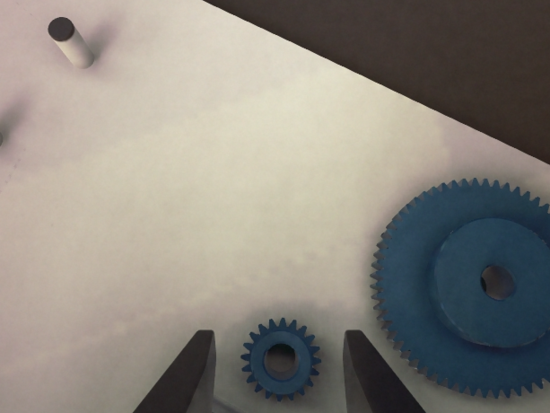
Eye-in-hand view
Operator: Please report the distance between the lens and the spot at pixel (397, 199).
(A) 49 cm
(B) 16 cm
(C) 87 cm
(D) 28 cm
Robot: (B)
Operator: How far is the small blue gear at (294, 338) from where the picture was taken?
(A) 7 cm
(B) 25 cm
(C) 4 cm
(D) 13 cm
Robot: (D)
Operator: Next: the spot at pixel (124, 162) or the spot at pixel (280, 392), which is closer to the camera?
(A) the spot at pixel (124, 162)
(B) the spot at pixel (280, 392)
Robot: (B)
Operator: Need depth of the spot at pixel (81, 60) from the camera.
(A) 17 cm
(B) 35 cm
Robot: (A)
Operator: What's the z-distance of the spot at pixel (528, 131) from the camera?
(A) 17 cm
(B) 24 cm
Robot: (A)
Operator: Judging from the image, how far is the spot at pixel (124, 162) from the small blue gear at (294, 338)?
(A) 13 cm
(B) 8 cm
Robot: (B)
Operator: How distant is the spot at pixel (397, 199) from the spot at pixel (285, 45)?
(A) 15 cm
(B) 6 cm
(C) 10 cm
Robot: (B)
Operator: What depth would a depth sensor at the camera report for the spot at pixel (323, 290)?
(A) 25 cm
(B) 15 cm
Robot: (B)
